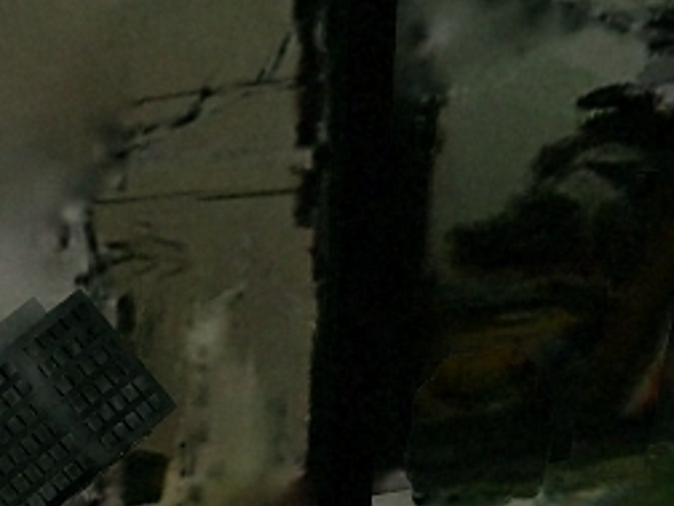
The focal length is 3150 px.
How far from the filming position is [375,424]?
13.127 ft

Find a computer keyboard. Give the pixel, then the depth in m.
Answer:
[46,413], 3.127 m

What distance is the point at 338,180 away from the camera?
12.448 ft

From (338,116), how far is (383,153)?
73 mm

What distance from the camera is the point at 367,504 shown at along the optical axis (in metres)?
4.068

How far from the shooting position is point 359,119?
12.263ft

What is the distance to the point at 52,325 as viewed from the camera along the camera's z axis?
3167mm

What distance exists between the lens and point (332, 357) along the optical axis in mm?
3929

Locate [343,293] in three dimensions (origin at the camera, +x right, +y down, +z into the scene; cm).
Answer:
(0.8, 4.9, 387.0)

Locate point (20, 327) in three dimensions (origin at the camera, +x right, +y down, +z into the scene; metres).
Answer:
(-0.319, 0.075, 3.169)

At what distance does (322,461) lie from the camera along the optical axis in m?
4.047

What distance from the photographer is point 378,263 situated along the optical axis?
3.863 metres
